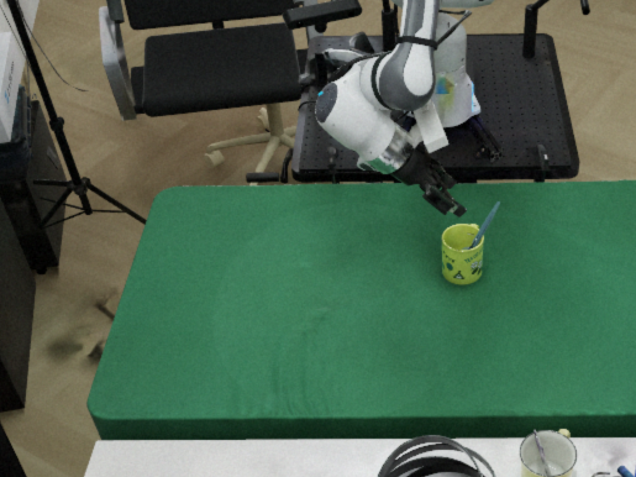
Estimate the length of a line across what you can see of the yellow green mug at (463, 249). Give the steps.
Real size: about 12.5 cm
Opposite edges: (463, 223), (463, 284)
Size in the image = 284 - 223 = 61 px
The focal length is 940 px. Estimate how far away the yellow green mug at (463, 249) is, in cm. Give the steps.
Distance = focal length * real size / size in the image = 940 * 12.5 / 61 = 192.6 cm
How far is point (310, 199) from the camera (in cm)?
217.1
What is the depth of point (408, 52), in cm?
158.5
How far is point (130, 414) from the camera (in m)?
1.726
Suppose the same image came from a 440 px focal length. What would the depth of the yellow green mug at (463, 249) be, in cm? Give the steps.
Distance = focal length * real size / size in the image = 440 * 12.5 / 61 = 90.2 cm
